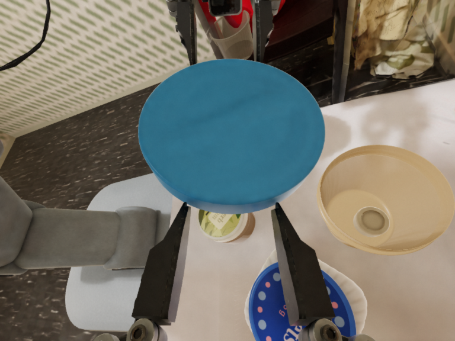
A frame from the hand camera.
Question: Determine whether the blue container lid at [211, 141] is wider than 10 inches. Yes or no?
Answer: no

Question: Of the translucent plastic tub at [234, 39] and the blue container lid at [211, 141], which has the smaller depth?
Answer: blue container lid

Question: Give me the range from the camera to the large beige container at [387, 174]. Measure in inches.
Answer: 11.8

